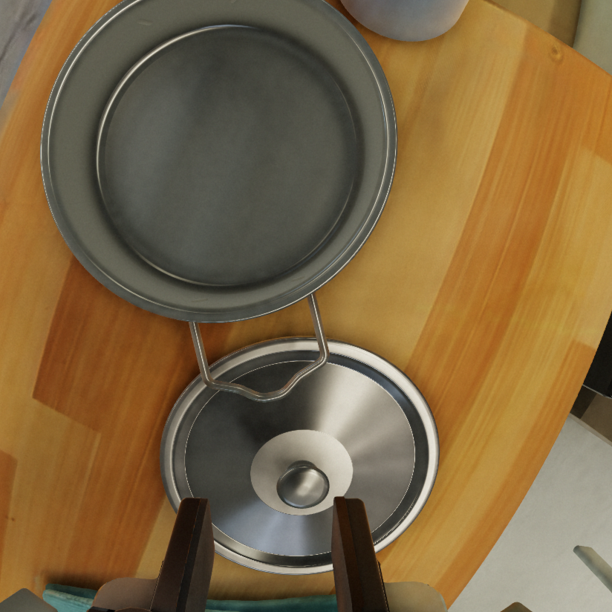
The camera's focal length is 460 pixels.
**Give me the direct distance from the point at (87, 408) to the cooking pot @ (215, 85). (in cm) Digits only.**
12.0

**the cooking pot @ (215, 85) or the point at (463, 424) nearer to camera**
cooking pot @ (215, 85)

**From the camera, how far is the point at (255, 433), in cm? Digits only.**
15.1

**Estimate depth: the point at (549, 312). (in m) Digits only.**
0.156

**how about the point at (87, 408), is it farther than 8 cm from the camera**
Yes.

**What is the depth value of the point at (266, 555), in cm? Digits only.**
16.3

